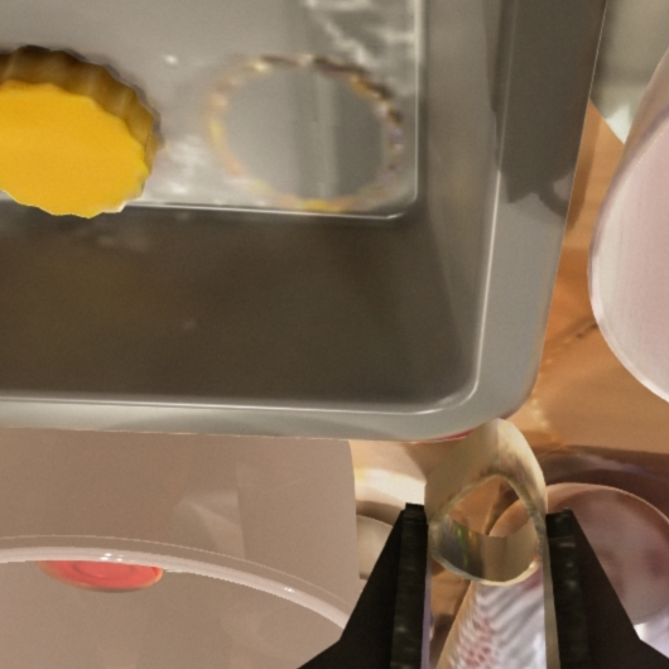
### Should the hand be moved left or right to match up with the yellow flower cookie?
left

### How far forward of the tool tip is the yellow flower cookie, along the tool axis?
0.095m

